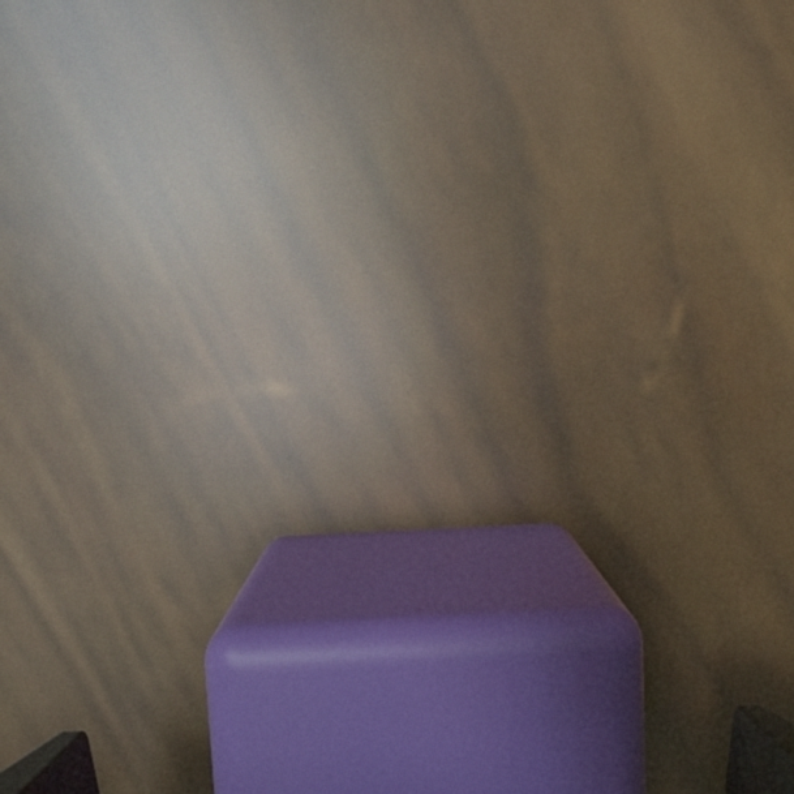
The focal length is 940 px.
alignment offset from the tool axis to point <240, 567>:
0.9 inches left, 0.5 inches up
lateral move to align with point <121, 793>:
1.6 inches left
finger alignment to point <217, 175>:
1.0 inches left, 2.5 inches up
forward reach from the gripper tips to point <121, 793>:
0.6 inches
